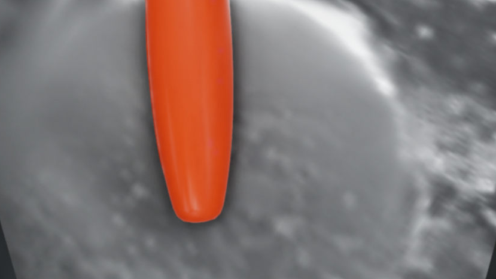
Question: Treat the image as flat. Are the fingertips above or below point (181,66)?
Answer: below

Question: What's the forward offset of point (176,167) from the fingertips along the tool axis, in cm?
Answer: 4.8

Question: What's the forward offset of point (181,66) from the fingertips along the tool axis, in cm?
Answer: 5.9

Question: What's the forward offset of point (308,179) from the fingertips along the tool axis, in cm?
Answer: 6.2

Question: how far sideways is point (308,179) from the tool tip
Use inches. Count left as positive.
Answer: -0.5

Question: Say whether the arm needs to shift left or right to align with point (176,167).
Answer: left

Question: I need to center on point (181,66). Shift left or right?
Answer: left

